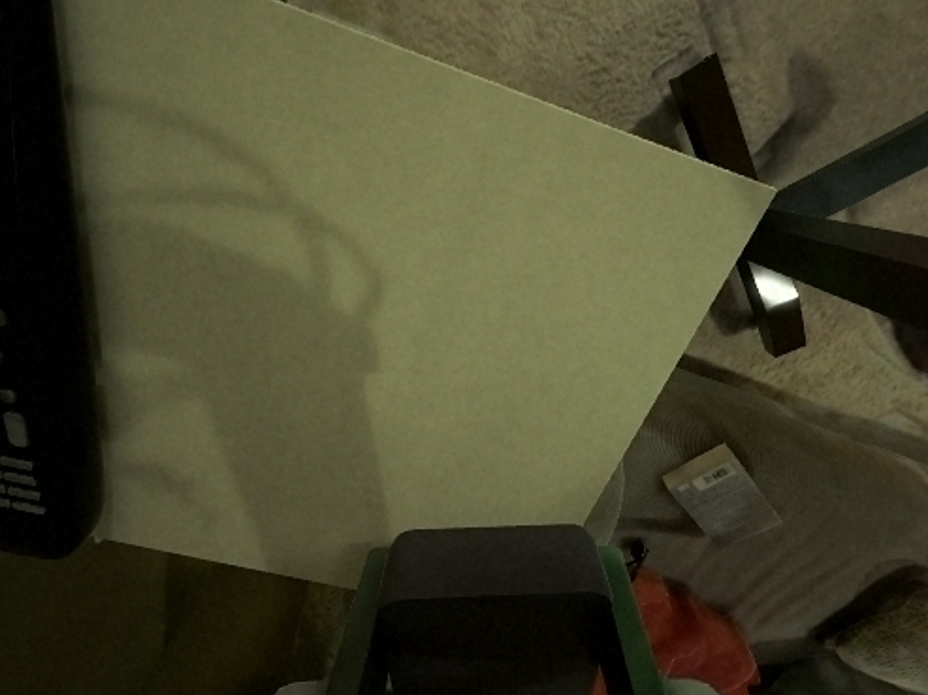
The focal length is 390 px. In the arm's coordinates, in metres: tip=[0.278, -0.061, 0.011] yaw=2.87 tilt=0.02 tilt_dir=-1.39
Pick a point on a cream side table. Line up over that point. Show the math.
Cream side table: at (369, 345)
Spot straight below the gripper: (493, 407)
Offset right in the image ≈ -0.050 m
Offset up in the image ≈ 0.030 m
Image right, in the arm's axes = (cos(yaw), sin(yaw)) = (cos(2.87), sin(2.87)) = (-0.963, 0.268)
Image up, in the arm's axes = (-sin(yaw), cos(yaw)) = (-0.268, -0.963)
Move = offset right × image right + offset up × image up = -0.050 × (-0.963, 0.268) + 0.030 × (-0.268, -0.963) = (0.040, -0.042) m
Target = tip + move = (0.278, -0.061) + (0.040, -0.042) = (0.318, -0.103) m
Distance to move = √(0.040² + (-0.042)²) = 0.058 m
Lined up before the move (within 0.02 m)? 0.058 ≥ 0.02, so no
